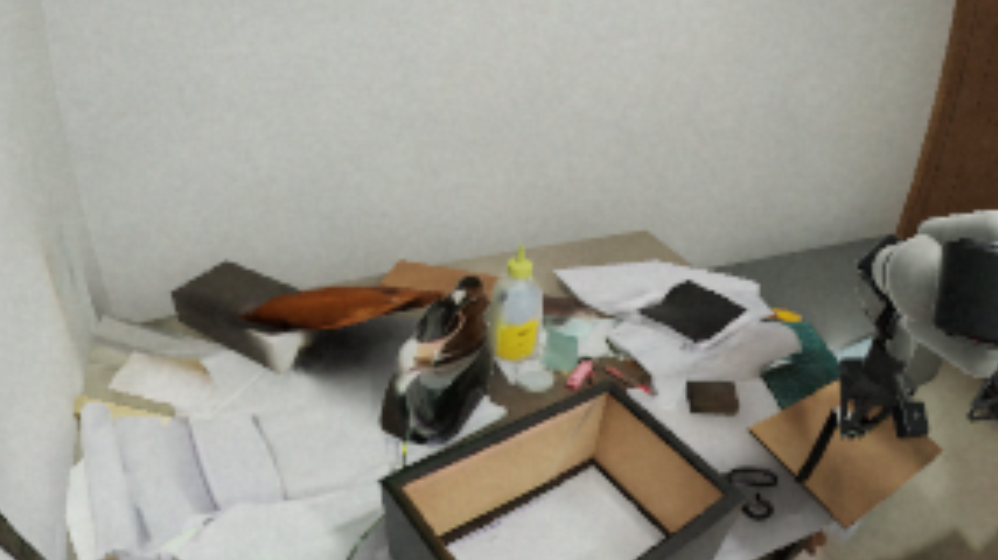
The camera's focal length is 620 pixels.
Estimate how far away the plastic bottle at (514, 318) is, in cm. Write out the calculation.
True size ≈ 14.7 cm
Opposite edges: (514, 280), (514, 359)
Size in the image = 359 − 280 = 79 px
Distance = focal length × true size / size in the image = 620 × 14.7 / 79 = 115.4 cm
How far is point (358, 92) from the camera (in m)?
1.379
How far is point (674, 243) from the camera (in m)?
2.032
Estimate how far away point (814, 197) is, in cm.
219.3
